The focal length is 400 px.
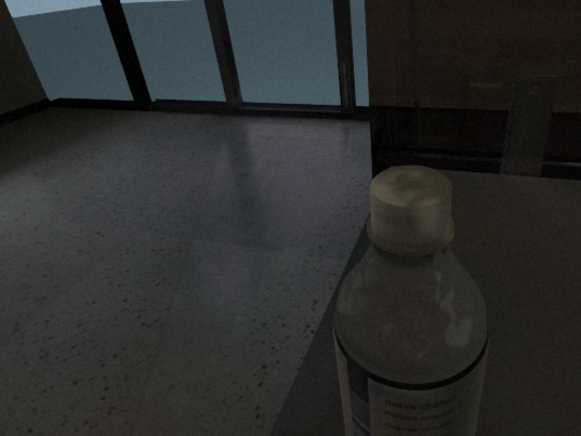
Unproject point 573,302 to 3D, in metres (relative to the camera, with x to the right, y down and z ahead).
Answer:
(0.248, 0.072, 0.312)

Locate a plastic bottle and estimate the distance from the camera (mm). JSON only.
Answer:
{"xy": [400, 379], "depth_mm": 146}

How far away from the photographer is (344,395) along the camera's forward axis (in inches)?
7.16

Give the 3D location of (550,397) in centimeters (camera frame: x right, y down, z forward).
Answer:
(18.1, 12.2, 25.8)

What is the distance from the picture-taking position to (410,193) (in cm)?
12.7

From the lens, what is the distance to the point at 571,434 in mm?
238

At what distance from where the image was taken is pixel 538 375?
0.889 feet

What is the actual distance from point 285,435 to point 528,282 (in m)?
0.24

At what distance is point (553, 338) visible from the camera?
29.1 centimetres

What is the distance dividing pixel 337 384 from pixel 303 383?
0.03 meters

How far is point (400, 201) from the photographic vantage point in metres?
0.12

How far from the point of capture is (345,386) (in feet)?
0.57

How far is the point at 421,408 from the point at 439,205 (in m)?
0.08

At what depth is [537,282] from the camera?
13.25 inches

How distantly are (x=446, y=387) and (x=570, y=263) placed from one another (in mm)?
296

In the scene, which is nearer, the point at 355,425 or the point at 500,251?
the point at 355,425
